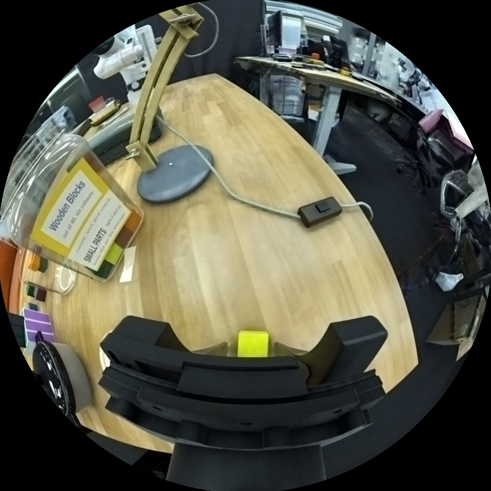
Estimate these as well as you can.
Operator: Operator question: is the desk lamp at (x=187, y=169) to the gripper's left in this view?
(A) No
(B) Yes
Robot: (B) Yes
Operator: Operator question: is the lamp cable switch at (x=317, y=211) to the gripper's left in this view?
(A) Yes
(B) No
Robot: (B) No
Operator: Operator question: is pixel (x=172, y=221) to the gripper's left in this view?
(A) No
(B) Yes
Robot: (B) Yes
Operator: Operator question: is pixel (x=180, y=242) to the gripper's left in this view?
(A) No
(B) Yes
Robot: (B) Yes
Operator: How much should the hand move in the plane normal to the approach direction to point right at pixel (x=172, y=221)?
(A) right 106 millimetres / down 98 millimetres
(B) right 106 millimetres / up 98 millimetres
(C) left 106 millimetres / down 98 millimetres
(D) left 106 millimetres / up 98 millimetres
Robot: (D) left 106 millimetres / up 98 millimetres
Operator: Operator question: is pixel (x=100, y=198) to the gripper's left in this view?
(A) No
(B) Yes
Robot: (B) Yes
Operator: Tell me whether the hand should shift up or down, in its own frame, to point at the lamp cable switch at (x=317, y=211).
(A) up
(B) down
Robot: (A) up
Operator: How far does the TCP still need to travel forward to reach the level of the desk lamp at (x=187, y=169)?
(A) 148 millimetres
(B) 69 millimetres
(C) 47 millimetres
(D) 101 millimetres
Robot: (A) 148 millimetres
